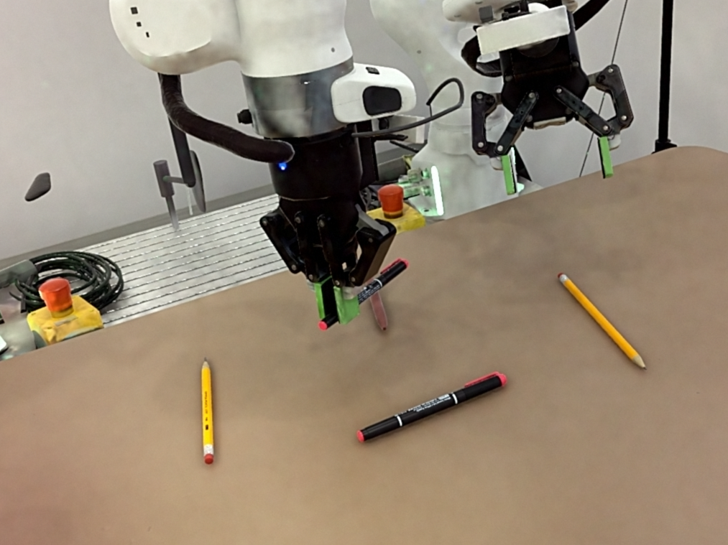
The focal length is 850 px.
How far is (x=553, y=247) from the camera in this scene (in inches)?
36.44

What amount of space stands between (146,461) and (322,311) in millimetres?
197

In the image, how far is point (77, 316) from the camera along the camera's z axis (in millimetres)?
1093

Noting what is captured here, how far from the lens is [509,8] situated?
786 mm

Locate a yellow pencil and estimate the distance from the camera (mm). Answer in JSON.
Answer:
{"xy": [205, 386], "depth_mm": 754}

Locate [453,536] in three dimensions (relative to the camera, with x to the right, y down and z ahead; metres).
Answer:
(0.059, 0.173, 0.560)

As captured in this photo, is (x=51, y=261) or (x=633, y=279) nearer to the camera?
(x=633, y=279)

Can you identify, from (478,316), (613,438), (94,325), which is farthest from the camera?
(94,325)

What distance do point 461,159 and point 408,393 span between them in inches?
25.20

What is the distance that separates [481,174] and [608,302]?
0.52 meters

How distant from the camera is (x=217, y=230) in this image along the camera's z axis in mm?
1460

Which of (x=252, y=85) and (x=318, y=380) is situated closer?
(x=252, y=85)

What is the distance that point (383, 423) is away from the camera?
0.66 metres

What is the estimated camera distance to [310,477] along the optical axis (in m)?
0.63

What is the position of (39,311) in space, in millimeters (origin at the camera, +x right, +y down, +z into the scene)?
(-426, 52, 1119)

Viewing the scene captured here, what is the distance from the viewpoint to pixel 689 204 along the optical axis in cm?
97.8

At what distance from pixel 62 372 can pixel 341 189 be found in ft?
1.15

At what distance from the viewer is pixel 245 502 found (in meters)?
0.62
